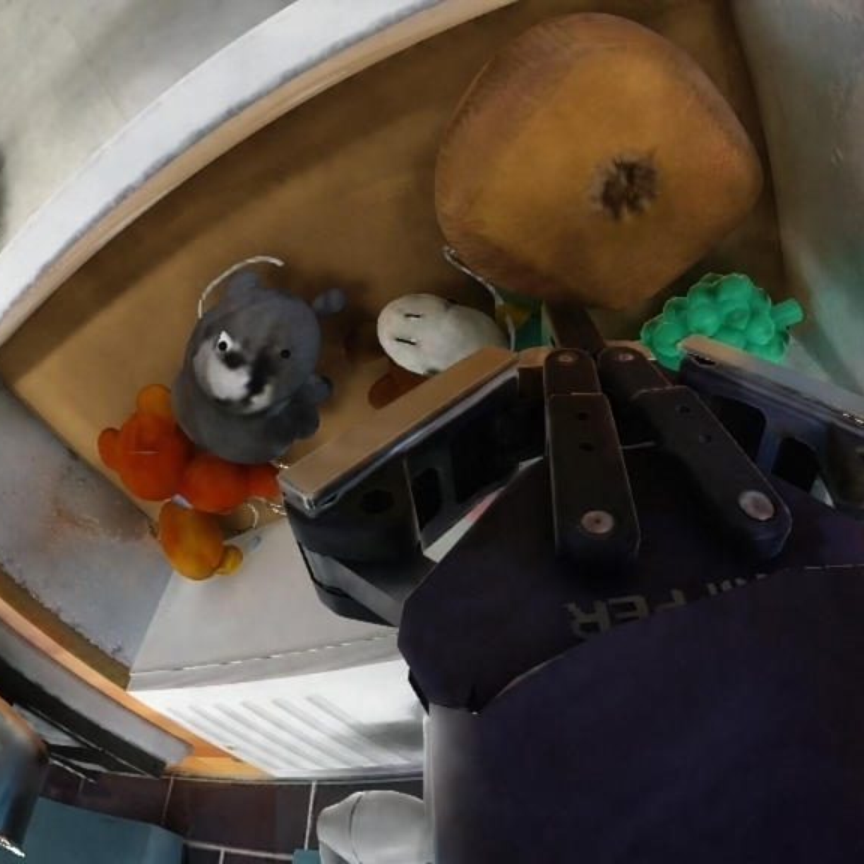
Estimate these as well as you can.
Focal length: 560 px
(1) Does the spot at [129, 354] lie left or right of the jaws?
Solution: left
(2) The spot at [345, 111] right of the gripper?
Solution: no
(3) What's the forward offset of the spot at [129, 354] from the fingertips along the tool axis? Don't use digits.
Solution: thirty millimetres
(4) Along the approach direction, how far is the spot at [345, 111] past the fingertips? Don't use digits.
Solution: twenty-three millimetres
